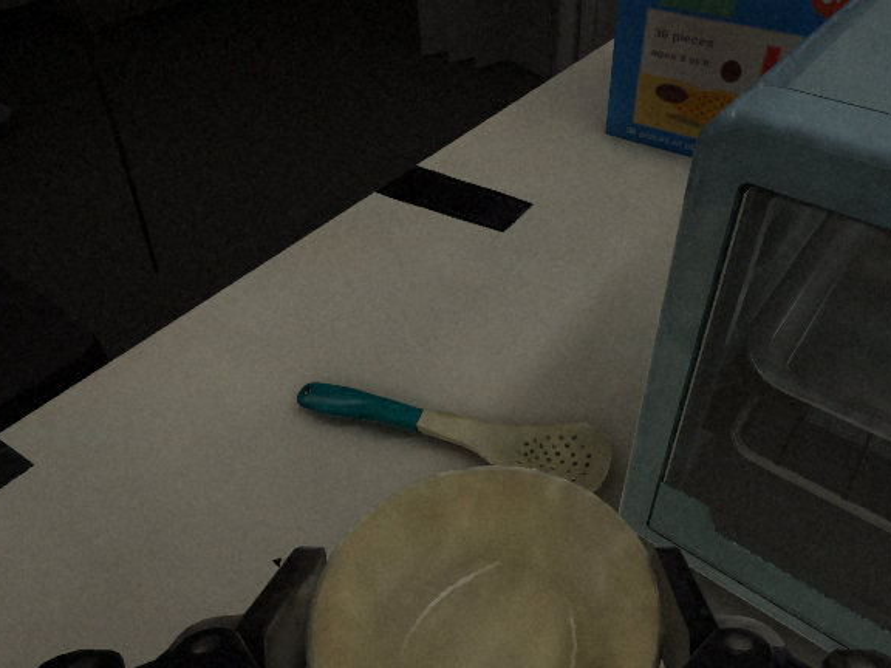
The side-to-side move that centers the gripper on the slotted spoon is 1.3 centimetres left.
The depth of the slotted spoon is 30.7 centimetres.
